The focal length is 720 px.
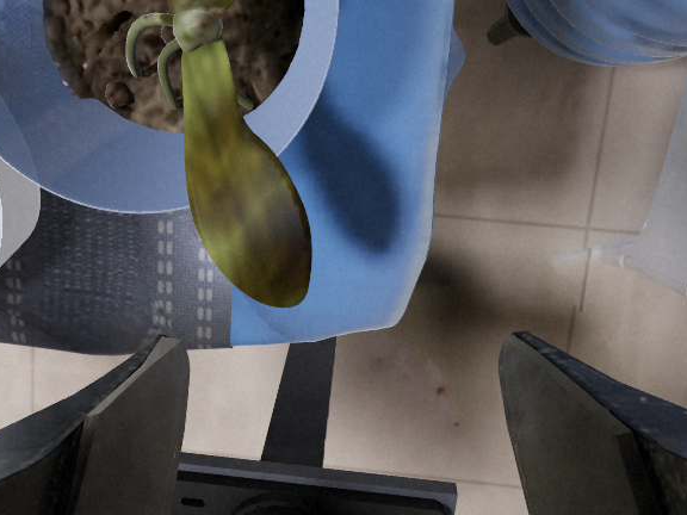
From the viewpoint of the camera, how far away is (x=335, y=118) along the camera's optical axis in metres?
0.379

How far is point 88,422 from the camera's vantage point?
9.7cm

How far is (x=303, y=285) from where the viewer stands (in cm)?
30.1

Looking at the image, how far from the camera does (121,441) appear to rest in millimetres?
106

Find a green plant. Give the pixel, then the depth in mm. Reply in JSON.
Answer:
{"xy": [248, 213], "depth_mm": 293}

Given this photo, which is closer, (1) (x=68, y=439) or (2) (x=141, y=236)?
(1) (x=68, y=439)

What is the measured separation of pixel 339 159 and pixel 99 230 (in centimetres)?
14.2

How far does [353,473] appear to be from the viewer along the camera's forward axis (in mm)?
452

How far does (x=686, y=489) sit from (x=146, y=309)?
1.212 ft

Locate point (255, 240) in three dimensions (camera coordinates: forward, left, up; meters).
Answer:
(0.295, 0.036, 0.007)

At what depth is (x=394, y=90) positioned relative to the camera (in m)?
0.373

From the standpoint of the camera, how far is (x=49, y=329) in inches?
16.69

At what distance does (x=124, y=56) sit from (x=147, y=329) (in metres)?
0.156

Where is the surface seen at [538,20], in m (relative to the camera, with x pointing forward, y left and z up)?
(0.859, -0.228, 0.277)

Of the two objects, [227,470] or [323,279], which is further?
[227,470]

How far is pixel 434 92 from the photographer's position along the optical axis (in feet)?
1.228

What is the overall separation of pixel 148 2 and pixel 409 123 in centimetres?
14.4

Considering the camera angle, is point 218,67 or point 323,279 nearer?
point 218,67
